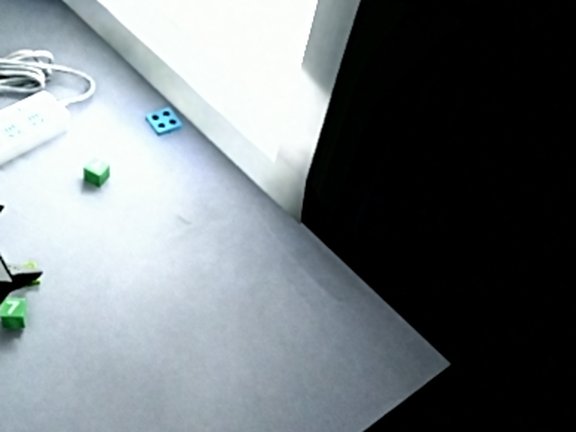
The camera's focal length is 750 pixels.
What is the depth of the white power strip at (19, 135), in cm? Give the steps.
Real size: about 7.6 cm
Edges: (7, 108), (27, 151)
Size in the image = sqrt((27 - 7)^2 + (151 - 108)^2) = 47 px
Distance = focal length * real size / size in the image = 750 * 7.6 / 47 = 121.3 cm
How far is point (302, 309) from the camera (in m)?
1.059
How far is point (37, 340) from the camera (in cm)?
97.7
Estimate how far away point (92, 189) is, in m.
1.135
